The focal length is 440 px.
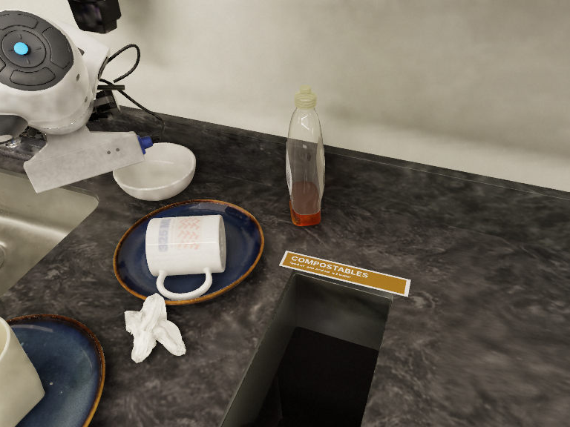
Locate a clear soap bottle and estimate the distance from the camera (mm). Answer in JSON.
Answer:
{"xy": [301, 192], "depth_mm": 655}

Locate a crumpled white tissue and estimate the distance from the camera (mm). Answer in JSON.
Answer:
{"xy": [153, 316], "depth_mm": 561}

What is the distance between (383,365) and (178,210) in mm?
405

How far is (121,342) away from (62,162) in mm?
235

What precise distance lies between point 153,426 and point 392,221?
45.5 cm

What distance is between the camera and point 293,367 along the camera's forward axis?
3.452 feet

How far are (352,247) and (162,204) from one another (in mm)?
333

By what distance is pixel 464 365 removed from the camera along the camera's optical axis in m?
0.530

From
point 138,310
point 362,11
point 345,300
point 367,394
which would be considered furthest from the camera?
point 367,394

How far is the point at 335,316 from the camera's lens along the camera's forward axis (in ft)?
2.286

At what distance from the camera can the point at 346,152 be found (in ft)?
2.317

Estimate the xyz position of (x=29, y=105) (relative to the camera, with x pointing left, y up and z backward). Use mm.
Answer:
(231, 98, -412)

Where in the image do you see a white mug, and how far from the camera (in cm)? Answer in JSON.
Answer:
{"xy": [205, 242], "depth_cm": 58.9}

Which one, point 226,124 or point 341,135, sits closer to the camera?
point 341,135

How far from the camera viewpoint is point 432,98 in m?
0.607

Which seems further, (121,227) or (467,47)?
(121,227)

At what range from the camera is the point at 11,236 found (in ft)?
3.032

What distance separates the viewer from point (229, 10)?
0.637 m

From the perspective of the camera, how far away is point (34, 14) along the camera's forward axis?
394 millimetres

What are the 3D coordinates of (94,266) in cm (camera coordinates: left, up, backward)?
(28.1, -7.9, -66.9)
